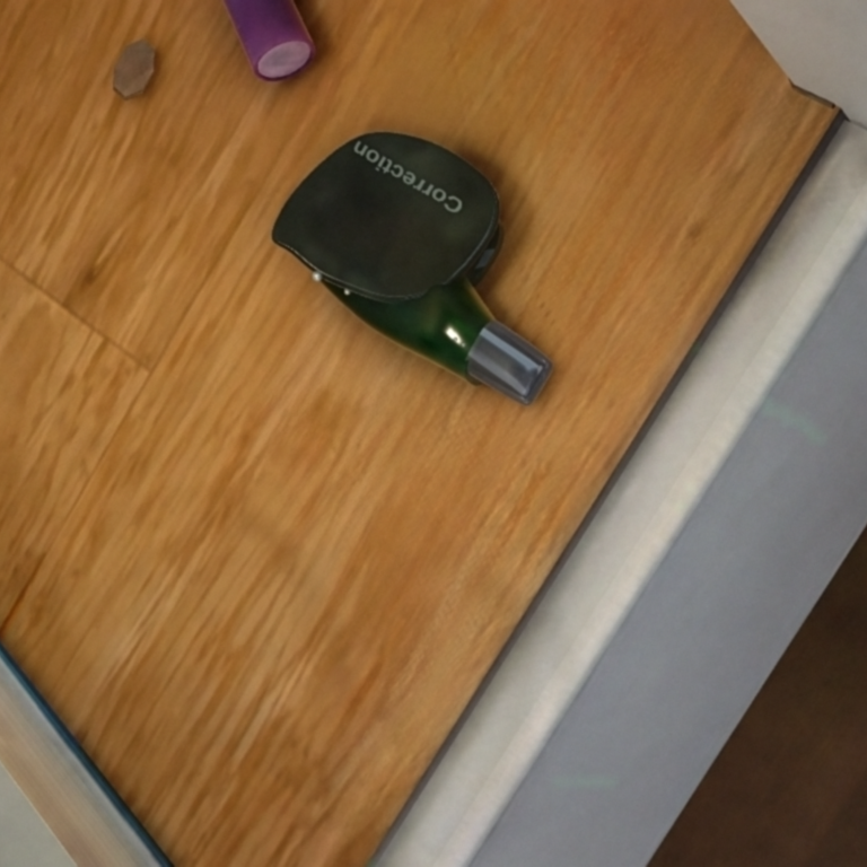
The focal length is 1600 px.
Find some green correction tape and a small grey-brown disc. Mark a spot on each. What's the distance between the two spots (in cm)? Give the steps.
Green correction tape: pixel (436, 226), depth: about 39.8 cm
Small grey-brown disc: pixel (137, 59), depth: about 48.1 cm
Gap across the image: about 10.7 cm
Depth gap = 48.1 - 39.8 = 8.3 cm
Straight-line distance = sqrt(gap across the image^2 + depth gap^2) = sqrt(10.7^2 + 8.3^2) = 13.5 cm
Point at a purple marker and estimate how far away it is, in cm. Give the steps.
Location: (269, 28)
Opposite edges: (242, 45), (301, 19)
Size in pixels = sqrt((301 - 242)^2 + (45 - 19)^2) = 64 px
Real size: about 1.8 cm
Distance = focal length * real size / size in pixels = 1600 * 1.8 / 64 = 45.0 cm
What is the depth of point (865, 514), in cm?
48.5
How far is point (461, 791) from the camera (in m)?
0.390
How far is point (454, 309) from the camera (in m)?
0.393
